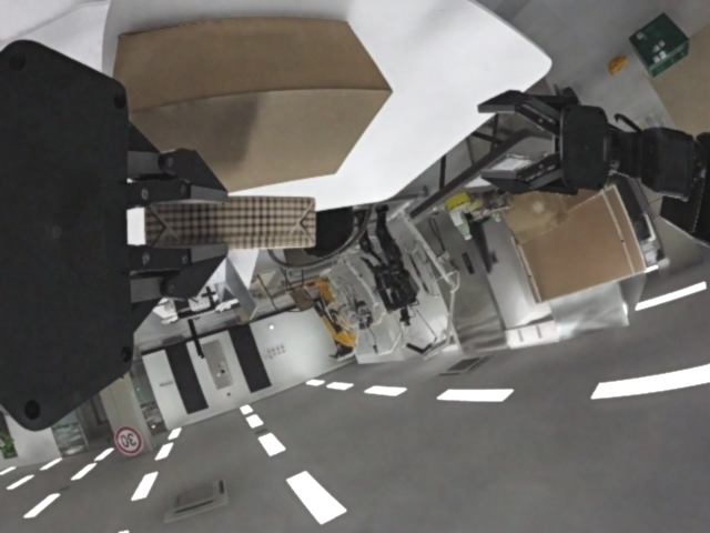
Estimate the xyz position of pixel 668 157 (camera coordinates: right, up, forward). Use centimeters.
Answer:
(20.5, 7.2, 12.4)

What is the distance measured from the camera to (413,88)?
409mm

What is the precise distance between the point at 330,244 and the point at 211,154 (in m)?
1.209

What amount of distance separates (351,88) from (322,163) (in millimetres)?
112

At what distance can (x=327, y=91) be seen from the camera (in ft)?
0.691

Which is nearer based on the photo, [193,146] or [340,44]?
[193,146]

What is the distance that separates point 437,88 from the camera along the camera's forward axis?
0.424 meters

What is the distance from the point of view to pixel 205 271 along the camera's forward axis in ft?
0.445

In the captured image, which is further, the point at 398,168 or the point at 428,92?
the point at 398,168

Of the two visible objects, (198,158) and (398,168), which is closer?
(198,158)

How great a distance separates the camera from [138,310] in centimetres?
9.4

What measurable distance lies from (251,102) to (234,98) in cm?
1.4

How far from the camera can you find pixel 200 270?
0.131m

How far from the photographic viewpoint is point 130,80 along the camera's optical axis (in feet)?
0.490

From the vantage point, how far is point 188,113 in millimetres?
172

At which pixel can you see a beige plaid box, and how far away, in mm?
(264, 228), 170 mm

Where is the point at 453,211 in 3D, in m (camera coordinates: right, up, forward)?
(0.456, 0.255, 1.401)
